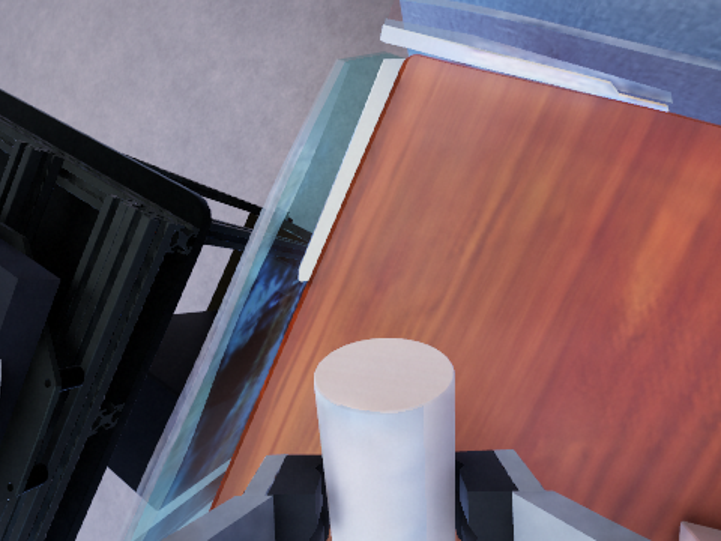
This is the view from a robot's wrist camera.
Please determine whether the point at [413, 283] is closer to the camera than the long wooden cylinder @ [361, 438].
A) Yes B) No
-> B) No
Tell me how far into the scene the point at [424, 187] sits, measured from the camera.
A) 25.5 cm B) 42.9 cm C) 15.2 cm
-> C) 15.2 cm
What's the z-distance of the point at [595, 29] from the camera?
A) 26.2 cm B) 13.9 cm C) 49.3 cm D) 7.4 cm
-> A) 26.2 cm
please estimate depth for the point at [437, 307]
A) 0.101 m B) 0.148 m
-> B) 0.148 m
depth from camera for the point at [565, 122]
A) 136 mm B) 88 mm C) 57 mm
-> A) 136 mm
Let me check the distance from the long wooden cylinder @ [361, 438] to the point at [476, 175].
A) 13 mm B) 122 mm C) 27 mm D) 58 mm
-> B) 122 mm
